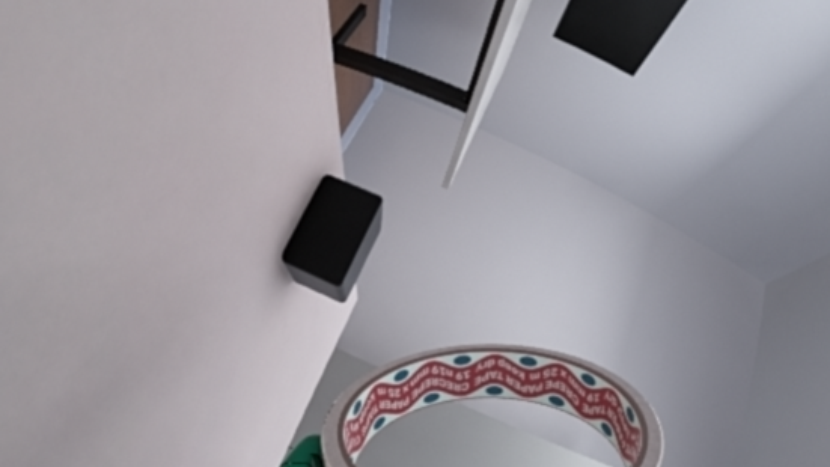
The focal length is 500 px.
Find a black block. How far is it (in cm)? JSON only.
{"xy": [338, 252], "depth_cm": 20.9}
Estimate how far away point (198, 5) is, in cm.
7.9
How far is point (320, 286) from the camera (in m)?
0.228
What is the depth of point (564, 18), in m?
1.514
